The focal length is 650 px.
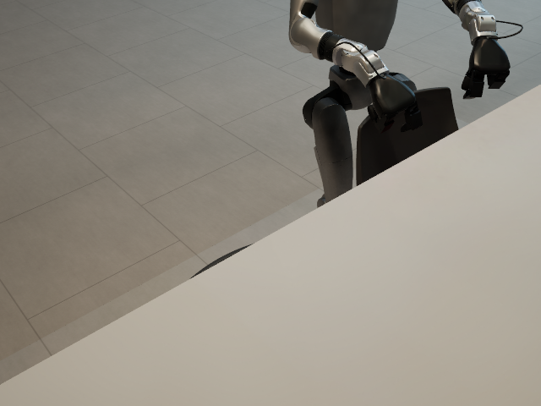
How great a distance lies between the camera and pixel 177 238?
7.999ft

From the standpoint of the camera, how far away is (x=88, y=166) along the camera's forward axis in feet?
9.52

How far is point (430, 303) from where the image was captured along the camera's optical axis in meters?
0.90

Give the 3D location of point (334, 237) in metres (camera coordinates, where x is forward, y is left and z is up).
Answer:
(1.030, -0.102, -0.054)

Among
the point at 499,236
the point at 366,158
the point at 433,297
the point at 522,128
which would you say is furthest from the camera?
the point at 366,158

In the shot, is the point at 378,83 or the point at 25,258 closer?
the point at 378,83

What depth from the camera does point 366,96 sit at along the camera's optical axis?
1.76 meters

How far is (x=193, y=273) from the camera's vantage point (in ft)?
7.46

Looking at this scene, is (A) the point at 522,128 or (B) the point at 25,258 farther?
(B) the point at 25,258

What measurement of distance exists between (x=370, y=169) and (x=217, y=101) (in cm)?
193.8

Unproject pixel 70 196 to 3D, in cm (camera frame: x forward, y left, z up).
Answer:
(271.7, 84.0, 2.7)

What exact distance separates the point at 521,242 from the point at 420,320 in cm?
23.6

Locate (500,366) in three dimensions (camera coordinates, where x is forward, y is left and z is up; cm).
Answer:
(80.5, -28.7, -20.4)

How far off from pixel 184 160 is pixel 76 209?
1.716 ft

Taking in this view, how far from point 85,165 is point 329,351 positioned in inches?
89.94

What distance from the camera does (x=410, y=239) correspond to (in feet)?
3.32

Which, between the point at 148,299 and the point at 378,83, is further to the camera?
the point at 148,299

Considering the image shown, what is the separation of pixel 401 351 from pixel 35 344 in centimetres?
155.0

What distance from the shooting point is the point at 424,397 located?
777 mm

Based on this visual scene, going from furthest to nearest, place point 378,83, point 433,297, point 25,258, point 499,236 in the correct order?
1. point 25,258
2. point 378,83
3. point 499,236
4. point 433,297

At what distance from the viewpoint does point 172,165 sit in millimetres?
2857

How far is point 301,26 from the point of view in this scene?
1446mm

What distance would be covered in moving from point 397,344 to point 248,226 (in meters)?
1.65
